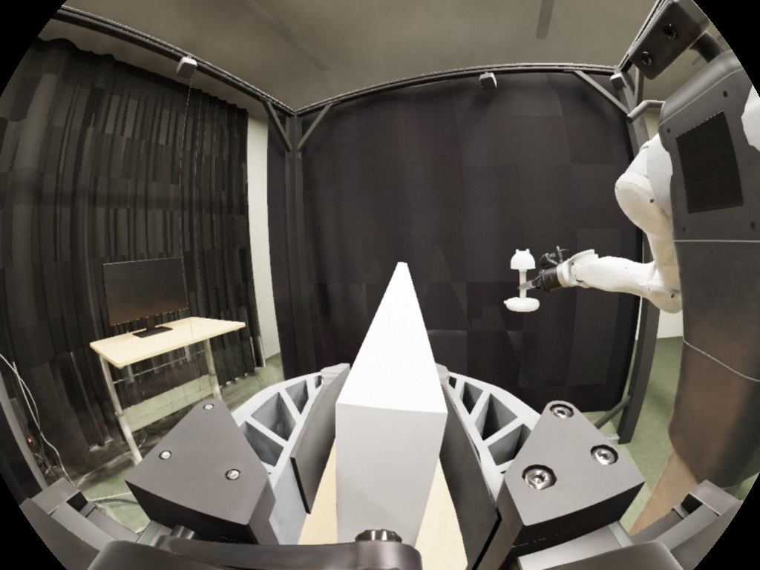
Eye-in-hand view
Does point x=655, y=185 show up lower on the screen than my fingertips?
no

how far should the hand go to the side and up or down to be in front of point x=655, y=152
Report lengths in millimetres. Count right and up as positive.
(327, 181)

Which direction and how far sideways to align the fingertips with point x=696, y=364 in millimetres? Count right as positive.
329

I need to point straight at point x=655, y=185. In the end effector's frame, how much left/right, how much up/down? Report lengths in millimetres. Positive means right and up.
(332, 142)

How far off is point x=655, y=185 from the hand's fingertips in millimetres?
390

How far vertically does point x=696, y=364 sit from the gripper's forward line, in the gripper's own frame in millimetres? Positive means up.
-51

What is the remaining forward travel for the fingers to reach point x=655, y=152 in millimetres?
137

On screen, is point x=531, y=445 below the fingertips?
yes

